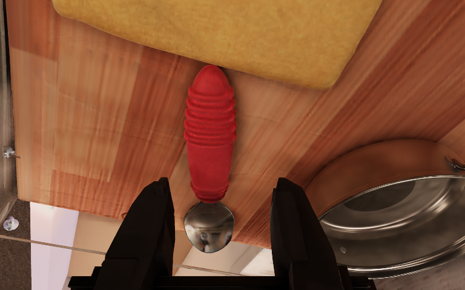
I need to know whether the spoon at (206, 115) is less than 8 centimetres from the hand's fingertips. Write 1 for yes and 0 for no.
1
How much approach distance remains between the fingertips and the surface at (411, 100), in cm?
3.3 centimetres or so.
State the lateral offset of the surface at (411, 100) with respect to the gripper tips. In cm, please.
About 8.5 centimetres right, I think.
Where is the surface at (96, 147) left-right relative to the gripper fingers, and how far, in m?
Best guess: 0.064 metres left.
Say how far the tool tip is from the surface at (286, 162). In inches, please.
roughly 1.9 inches
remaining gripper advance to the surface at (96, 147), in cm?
2.9 centimetres from the fingertips.
